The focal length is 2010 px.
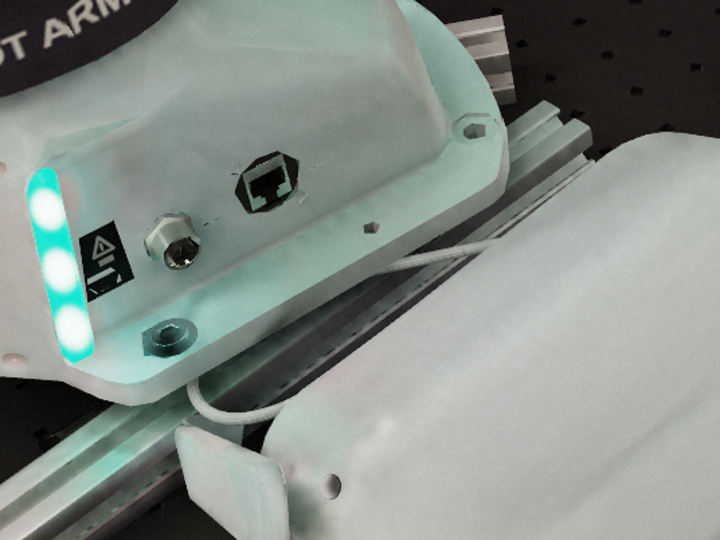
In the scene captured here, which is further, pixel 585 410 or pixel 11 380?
pixel 11 380

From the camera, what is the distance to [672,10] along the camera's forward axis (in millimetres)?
800

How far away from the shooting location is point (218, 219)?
65.2 cm

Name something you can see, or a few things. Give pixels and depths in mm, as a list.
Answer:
- white rounded block (543, 431): 550 mm

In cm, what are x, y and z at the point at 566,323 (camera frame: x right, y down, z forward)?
(5.7, 1.5, 55.1)

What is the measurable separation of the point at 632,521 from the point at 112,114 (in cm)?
19.8

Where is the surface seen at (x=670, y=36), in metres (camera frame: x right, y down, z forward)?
(0.123, -0.092, 0.789)

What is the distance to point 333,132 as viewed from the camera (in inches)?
25.84

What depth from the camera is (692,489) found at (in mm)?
564

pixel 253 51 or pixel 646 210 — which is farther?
pixel 253 51

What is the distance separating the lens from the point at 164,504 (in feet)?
2.177

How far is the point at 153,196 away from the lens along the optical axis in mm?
632

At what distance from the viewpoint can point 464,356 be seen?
1.818ft

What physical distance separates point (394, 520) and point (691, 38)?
311 millimetres

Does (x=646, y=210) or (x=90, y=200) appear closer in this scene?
(x=646, y=210)

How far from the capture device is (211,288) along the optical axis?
66.3cm

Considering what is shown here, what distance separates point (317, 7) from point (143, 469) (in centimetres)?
15.9

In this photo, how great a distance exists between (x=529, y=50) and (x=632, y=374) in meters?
0.270
